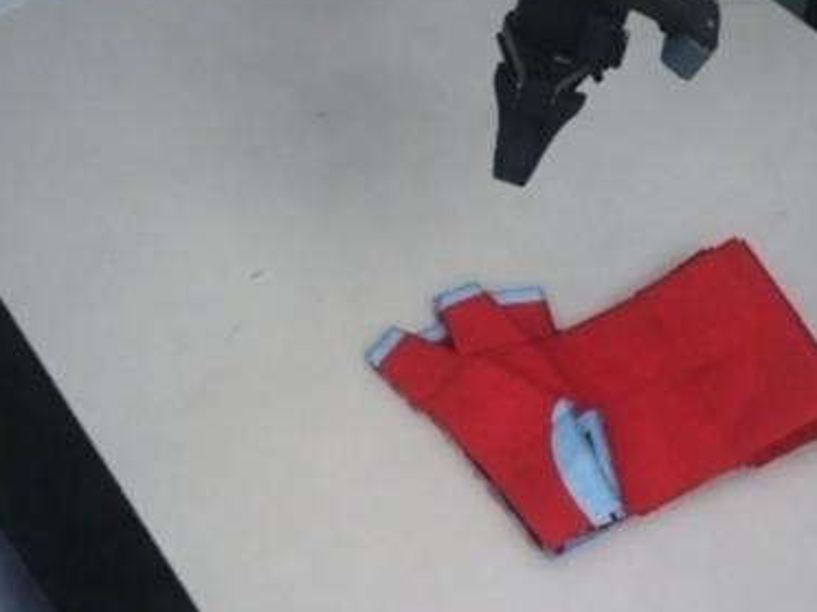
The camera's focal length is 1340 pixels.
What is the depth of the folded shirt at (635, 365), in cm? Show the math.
True span ≈ 25.2 cm
Edge pixels: (456, 445), (788, 298)
Apparent span = √((788 − 456)² + (445 − 298)²) = 363 px
Depth = focal length × true span / apparent span = 1340 × 25.2 / 363 = 93.0 cm
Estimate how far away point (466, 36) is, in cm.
119.3
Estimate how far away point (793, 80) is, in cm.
111.0
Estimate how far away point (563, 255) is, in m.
1.040
